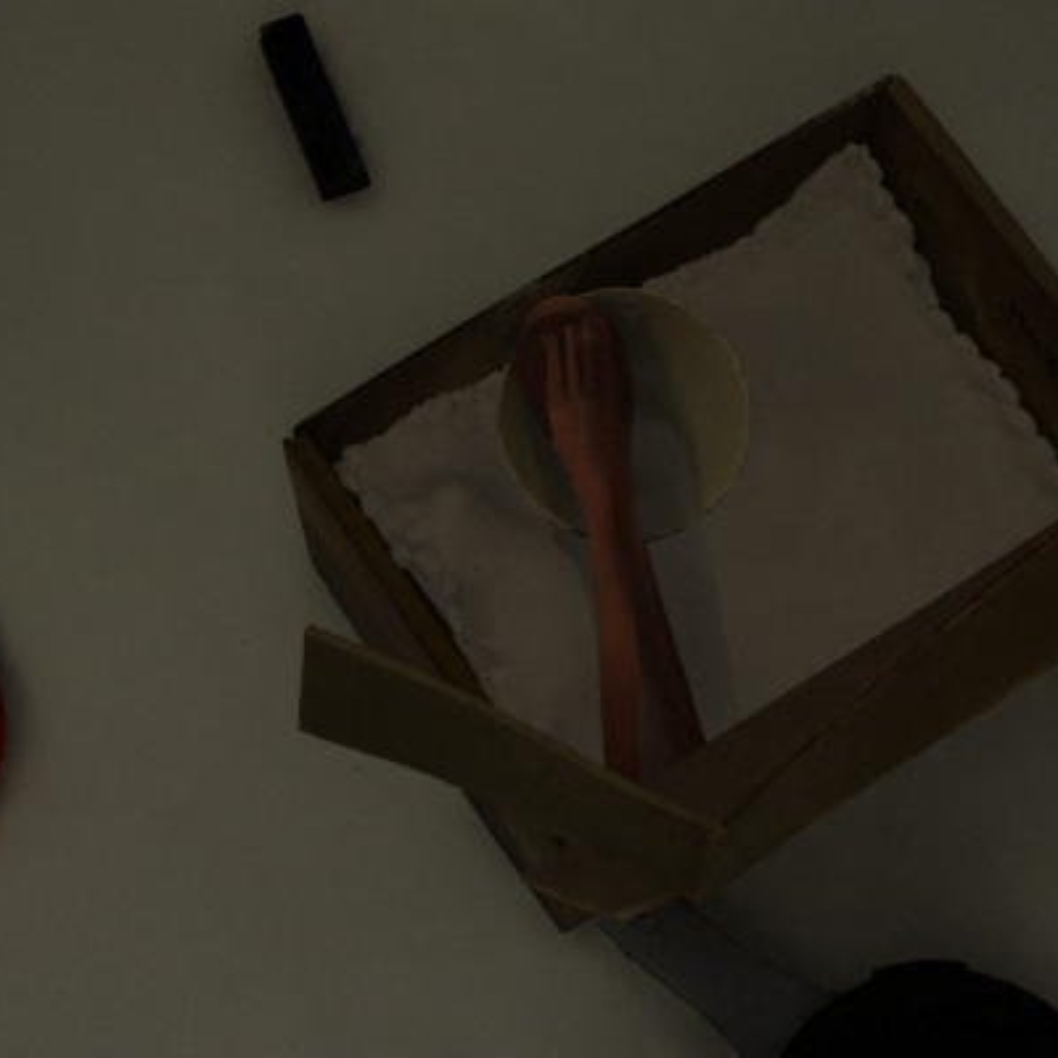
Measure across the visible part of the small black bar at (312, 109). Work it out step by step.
True size ≈ 7.0 cm
Edges: (276, 21), (348, 195)
Size in the image = √((348 - 276)² + (195 - 21)²) = 188 px
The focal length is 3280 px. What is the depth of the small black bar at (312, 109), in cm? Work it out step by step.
Depth = focal length · true size / size in the image = 3280 · 7.0 / 188 = 122.1 cm
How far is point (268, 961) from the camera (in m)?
1.062
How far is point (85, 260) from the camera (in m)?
1.163
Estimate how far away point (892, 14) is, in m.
1.215
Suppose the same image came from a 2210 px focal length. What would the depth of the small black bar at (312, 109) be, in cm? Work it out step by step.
Depth = focal length · true size / size in the image = 2210 · 7.0 / 188 = 82.3 cm
